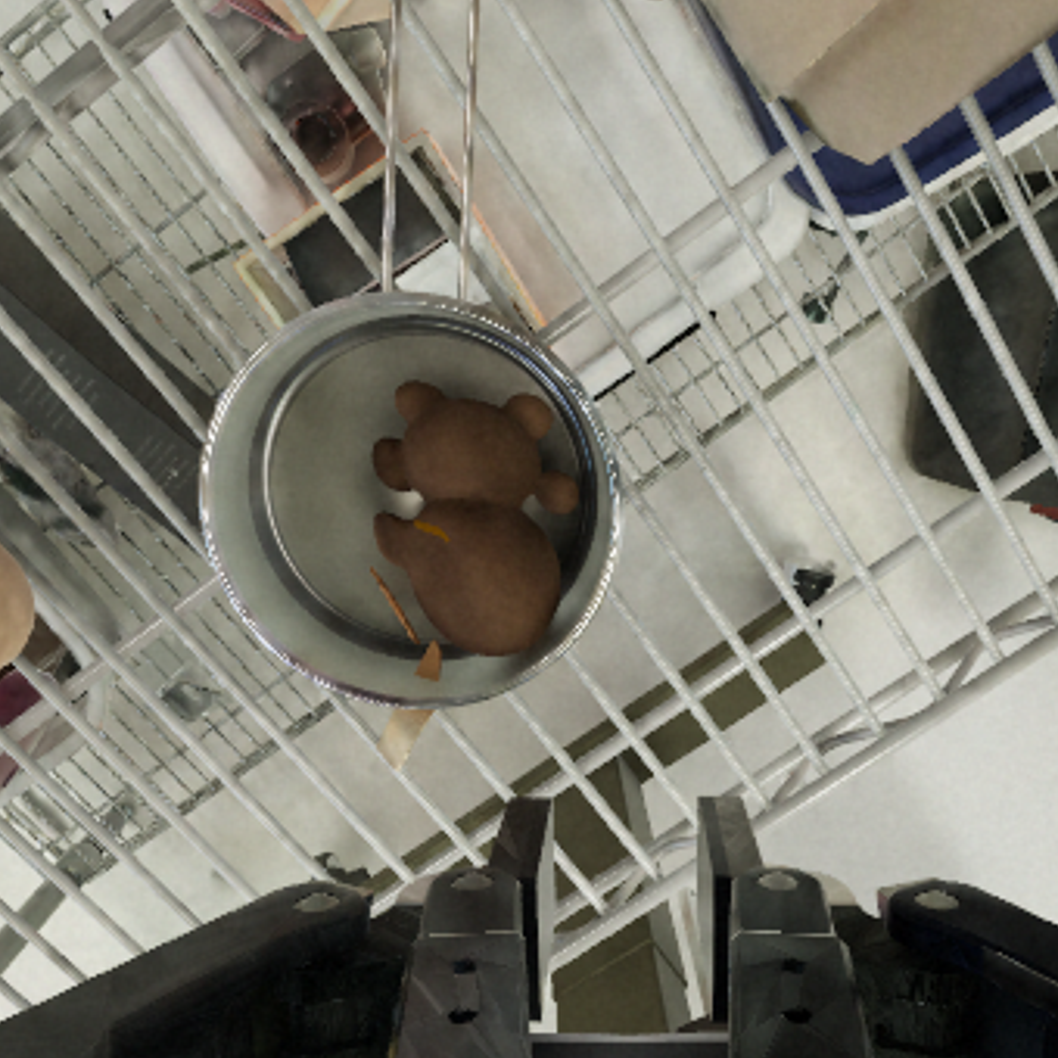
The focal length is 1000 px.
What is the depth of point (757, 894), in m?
0.122
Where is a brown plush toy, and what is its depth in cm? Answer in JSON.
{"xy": [486, 546], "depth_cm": 23.5}
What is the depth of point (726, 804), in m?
0.164
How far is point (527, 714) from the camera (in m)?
0.284
